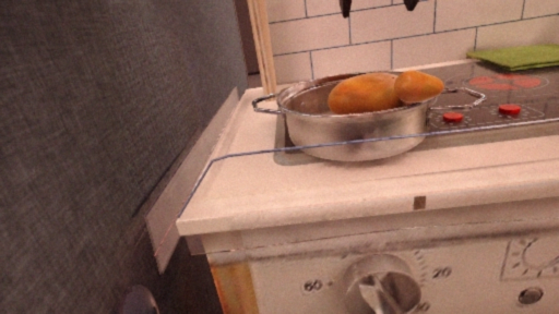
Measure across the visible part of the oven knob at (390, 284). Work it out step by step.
Actual size: about 4.0 cm
Edge pixels: (343, 284), (419, 284)
Size in the image = 419 - 343 = 76 px
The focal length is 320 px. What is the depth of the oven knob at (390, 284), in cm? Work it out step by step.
Depth = focal length * actual size / size in the image = 320 * 4.0 / 76 = 16.8 cm
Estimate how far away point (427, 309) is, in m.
0.198
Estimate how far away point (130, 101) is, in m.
0.284
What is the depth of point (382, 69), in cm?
39.9
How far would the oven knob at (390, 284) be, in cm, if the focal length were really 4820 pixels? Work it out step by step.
Depth = focal length * actual size / size in the image = 4820 * 4.0 / 76 = 253.7 cm
